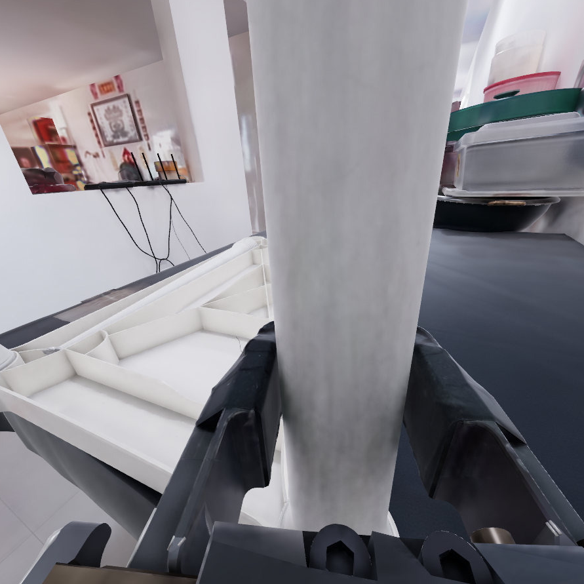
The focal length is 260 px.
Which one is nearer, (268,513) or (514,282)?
(268,513)

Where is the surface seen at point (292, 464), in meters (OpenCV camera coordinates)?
(0.000, 0.056, 0.082)

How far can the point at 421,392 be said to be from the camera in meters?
0.066

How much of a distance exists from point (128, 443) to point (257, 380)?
0.224m

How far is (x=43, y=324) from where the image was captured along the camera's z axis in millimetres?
423

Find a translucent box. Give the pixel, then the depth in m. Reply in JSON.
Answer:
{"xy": [579, 160], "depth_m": 0.582}

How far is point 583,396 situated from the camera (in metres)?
0.230

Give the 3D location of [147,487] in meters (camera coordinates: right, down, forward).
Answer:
(-0.104, 0.142, 0.185)

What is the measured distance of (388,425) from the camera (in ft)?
0.214

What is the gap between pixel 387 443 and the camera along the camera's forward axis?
0.069 metres

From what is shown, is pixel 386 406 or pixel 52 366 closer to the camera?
pixel 386 406

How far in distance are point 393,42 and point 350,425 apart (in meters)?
0.070

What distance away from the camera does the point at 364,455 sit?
0.067m

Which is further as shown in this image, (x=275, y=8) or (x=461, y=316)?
(x=461, y=316)

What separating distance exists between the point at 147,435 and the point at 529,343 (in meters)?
0.417

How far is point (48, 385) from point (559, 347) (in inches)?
22.38

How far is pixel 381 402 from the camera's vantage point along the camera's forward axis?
0.060 metres

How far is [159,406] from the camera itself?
24.7cm
